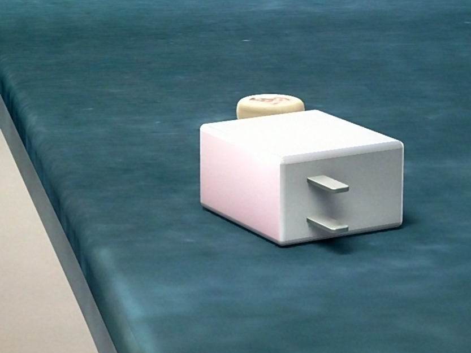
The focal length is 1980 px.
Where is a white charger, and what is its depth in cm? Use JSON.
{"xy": [263, 158], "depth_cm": 61.3}
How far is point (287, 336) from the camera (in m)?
0.532
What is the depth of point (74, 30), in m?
0.954
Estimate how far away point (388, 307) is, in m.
0.556
